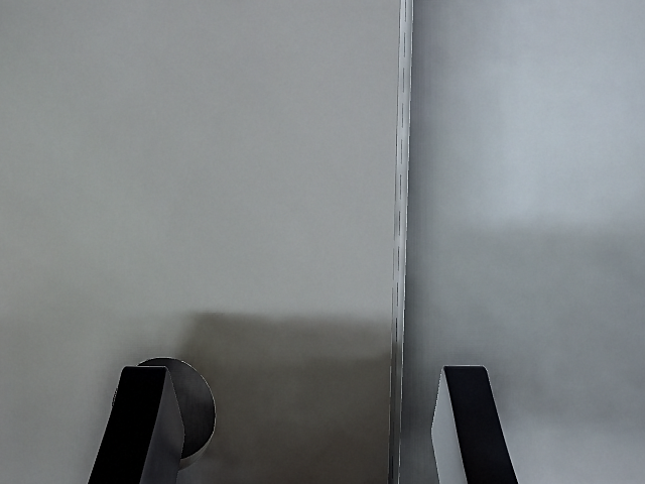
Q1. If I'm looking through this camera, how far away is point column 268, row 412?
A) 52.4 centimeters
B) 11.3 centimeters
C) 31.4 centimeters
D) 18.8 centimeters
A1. B

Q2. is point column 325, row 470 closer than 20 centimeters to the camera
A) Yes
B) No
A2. A

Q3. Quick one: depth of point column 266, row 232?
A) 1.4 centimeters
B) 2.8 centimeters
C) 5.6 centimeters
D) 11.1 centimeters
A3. D

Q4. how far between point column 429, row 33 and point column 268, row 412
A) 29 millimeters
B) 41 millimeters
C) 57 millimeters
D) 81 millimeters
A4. D

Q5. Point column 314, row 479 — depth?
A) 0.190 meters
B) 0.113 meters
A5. B

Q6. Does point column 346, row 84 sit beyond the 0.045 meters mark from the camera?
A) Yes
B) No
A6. A

